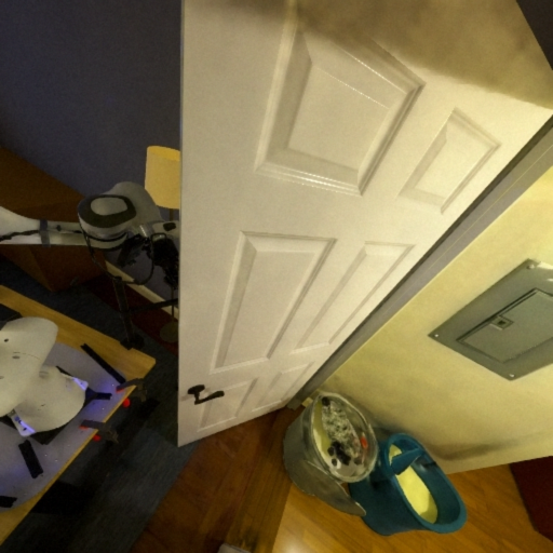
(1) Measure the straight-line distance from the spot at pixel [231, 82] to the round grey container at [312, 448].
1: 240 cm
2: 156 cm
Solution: 2
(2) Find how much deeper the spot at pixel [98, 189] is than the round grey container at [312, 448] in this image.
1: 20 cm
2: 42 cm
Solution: 2
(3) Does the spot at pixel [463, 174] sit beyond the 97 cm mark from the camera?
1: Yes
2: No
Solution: 2
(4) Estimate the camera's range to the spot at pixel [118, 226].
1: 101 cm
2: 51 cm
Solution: 2
